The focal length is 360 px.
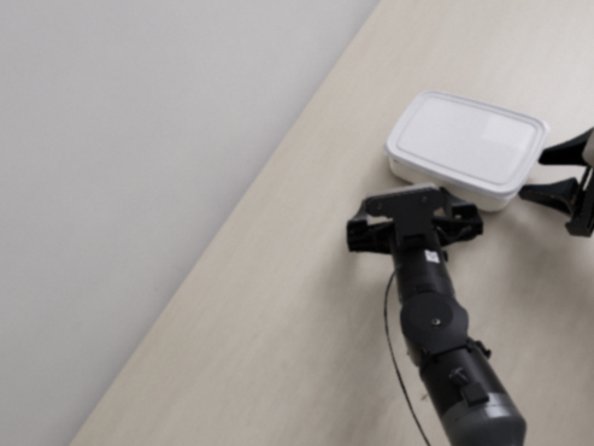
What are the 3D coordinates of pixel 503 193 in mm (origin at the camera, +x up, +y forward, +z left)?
(36, 446, -255)

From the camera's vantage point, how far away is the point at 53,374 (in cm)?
44.7

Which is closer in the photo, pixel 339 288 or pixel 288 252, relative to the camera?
pixel 339 288

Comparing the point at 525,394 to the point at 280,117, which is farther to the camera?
the point at 280,117

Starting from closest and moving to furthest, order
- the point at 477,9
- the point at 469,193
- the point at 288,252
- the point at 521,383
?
1. the point at 521,383
2. the point at 469,193
3. the point at 288,252
4. the point at 477,9

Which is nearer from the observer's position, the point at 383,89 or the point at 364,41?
the point at 383,89

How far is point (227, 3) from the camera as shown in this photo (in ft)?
1.458

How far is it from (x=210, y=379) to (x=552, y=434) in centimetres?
41.0

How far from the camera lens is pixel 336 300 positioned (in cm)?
50.4

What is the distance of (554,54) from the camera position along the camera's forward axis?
1.924ft

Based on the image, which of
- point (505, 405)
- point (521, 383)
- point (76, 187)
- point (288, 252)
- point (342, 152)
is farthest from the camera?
point (342, 152)

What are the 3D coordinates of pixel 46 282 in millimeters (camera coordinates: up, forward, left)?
(-65, 393, 272)

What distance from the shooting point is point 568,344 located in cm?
41.3

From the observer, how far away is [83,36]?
33.0 centimetres

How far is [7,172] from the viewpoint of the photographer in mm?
323

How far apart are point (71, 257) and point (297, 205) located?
12.59 inches

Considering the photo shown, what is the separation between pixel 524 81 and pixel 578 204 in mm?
277

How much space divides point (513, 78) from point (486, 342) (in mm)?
426

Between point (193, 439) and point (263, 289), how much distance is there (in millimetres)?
214

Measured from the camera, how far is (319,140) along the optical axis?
0.636 m

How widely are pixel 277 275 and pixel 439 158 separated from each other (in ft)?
0.928

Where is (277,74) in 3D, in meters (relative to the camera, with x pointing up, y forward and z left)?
(0.237, 0.576, 0.031)

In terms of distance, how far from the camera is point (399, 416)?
42.5cm
